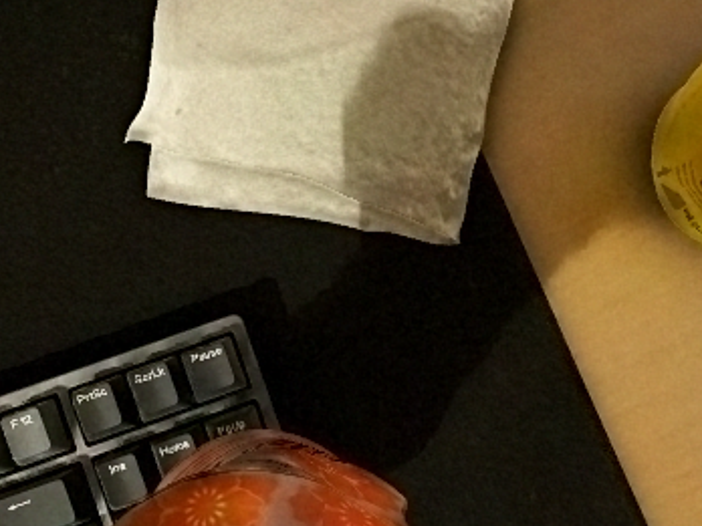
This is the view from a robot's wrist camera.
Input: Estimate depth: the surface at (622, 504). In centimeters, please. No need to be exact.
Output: Close to 29 centimeters.
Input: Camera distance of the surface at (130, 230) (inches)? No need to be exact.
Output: 11 inches.
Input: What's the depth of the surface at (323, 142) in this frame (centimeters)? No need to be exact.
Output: About 29 centimeters.
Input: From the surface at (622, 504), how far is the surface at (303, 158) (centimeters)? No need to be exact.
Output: I get 17 centimeters.
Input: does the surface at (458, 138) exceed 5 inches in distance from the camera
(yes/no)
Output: Yes
